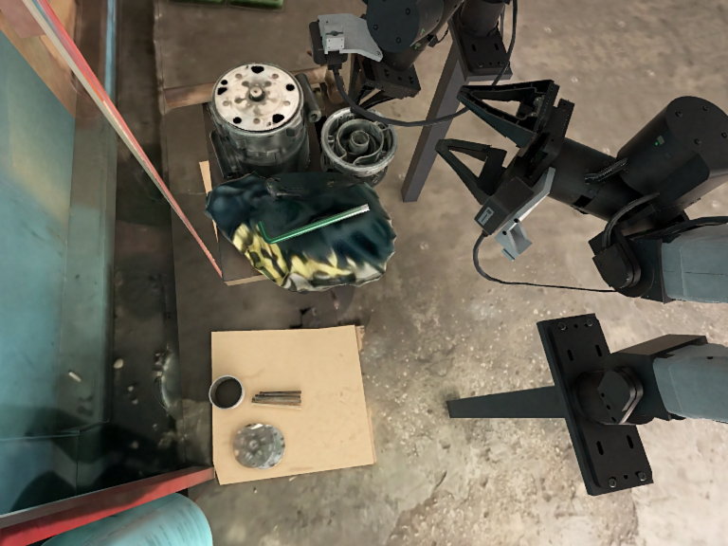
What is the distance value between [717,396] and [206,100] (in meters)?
0.680

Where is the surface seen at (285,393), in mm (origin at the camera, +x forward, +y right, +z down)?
(1011, -193, 298)

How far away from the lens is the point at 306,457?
0.973 m

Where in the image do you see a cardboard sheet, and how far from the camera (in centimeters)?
[346, 439], 99.5 centimeters

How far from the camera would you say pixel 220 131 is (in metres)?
0.496

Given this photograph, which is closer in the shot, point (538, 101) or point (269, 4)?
point (538, 101)

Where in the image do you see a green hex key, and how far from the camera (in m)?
(318,225), 0.495 m

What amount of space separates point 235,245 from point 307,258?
9.5 cm

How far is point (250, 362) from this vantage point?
1.035 meters

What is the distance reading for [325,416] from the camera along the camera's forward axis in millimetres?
1008

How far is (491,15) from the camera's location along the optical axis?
0.657m

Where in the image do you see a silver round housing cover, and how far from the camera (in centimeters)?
(354, 136), 58.7 centimeters

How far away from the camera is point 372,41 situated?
48.0 cm

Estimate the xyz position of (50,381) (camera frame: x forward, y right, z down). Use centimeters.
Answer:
(89.3, -68.2, 23.6)

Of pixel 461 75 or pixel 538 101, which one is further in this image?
pixel 461 75

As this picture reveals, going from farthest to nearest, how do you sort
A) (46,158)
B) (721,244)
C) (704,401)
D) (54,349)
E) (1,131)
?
(46,158) → (54,349) → (1,131) → (704,401) → (721,244)

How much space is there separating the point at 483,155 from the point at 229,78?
0.314 metres

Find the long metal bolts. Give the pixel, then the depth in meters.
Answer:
(264,396), 1.002 meters

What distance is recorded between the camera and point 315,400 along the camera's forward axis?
1.018 metres

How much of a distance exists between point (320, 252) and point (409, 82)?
236 mm

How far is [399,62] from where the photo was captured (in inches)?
19.22
